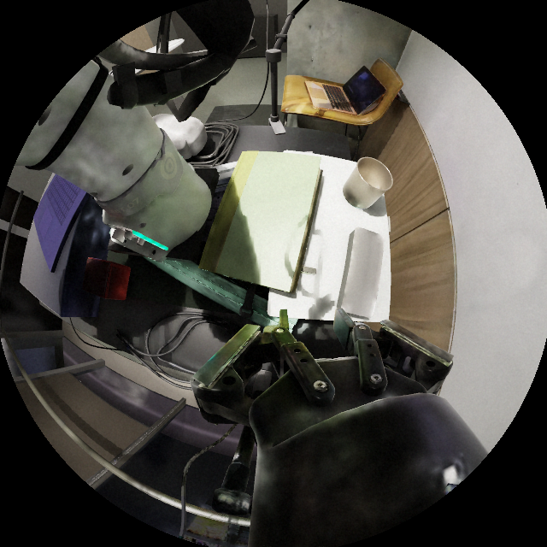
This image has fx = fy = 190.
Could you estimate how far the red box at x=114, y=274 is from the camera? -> 28.5 centimeters.
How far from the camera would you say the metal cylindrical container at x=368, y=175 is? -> 27.9 centimeters, roughly.
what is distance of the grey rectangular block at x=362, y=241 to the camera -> The camera is 26.2 centimeters from the grey rectangular block at x=362, y=241.
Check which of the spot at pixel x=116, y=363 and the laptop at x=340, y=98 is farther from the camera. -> The spot at pixel x=116, y=363, by depth.
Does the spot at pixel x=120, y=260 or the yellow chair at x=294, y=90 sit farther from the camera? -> The yellow chair at x=294, y=90 is deeper.
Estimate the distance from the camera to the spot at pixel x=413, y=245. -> Roughly 59.6 centimeters from the viewpoint.
